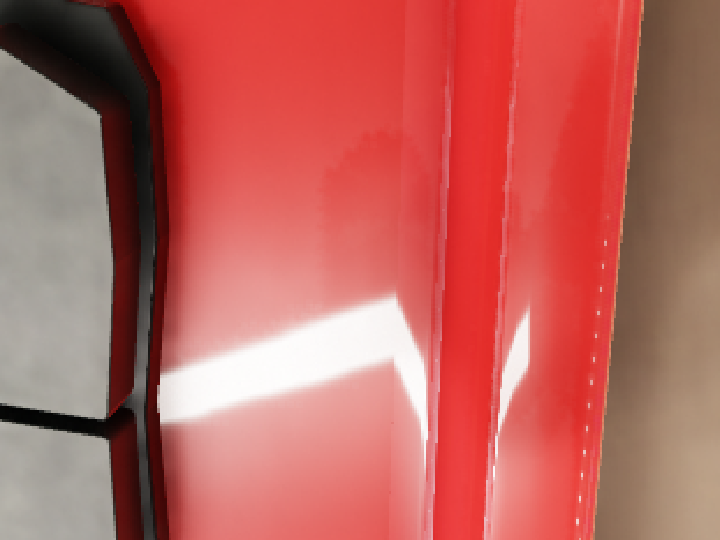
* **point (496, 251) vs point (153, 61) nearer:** Point (496, 251)
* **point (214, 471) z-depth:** 7.7 inches
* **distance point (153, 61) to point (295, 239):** 1.2 inches
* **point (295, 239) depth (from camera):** 7.1 inches
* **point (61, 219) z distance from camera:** 6.7 inches
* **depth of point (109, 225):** 6.6 inches
